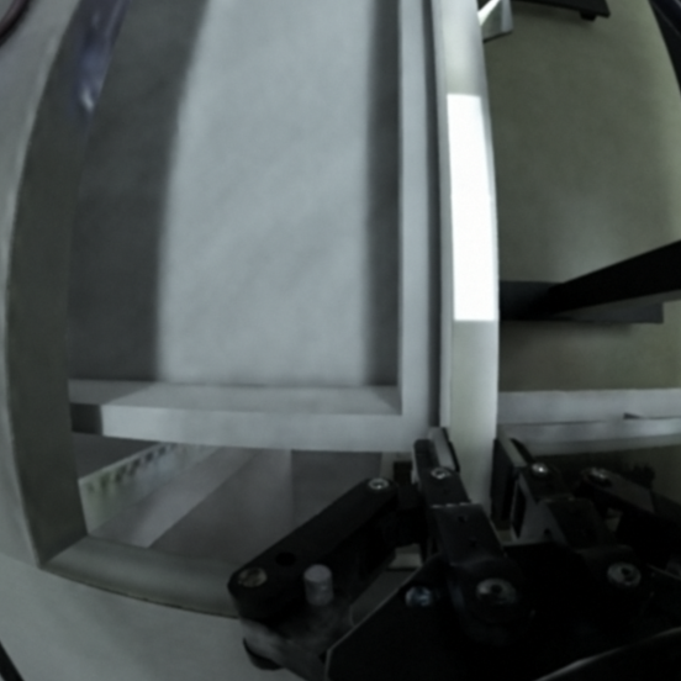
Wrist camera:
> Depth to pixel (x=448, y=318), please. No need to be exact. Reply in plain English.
Pixel (x=448, y=318) lies at roughly 15cm from the camera.
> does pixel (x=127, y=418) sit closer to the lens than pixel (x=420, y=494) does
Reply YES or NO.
NO.
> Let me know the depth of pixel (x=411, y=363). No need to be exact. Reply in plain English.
From where the picture was taken, pixel (x=411, y=363) is about 17cm away.
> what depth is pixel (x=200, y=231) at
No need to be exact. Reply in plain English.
The depth of pixel (x=200, y=231) is 31cm.
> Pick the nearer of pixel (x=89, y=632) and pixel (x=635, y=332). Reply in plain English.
Of pixel (x=89, y=632) and pixel (x=635, y=332), the camera is closer to pixel (x=89, y=632).
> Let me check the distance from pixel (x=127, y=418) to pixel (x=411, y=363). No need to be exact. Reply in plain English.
Between pixel (x=127, y=418) and pixel (x=411, y=363), the distance is 14cm.
